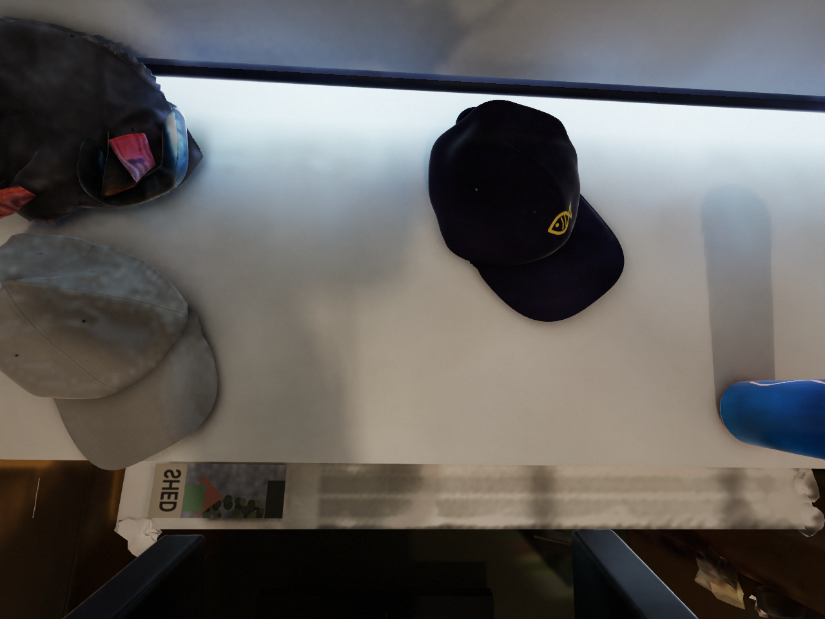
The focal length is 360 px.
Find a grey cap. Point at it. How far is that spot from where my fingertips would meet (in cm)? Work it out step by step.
Where the fingertips would meet: pixel (390, 574), depth ≈ 6.6 cm
Grey cap: pixel (131, 333), depth ≈ 33.1 cm
Ahead = object depth − fingertip depth = 33.1 − 6.6 = 26.5 cm
Right of the fingertips ≈ -25.7 cm
Down from the fingertips ≈ -2.7 cm
Straight-line distance = √(ahead² + right² + down²) = √(26.5² + (-25.7)² + (-2.7)²) = 37.0 cm
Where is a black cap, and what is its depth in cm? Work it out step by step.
Location: (570, 251)
Opposite edges: (468, 107), (567, 317)
Size in the image = √((567 − 468)² + (317 − 107)²) = 232 px
Real size ≈ 26.0 cm
Depth = focal length × real size ÷ size in the image = 360 × 26.0 ÷ 232 = 40.3 cm
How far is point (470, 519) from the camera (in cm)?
50.8
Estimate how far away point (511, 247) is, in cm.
37.8
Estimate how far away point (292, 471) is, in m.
0.51
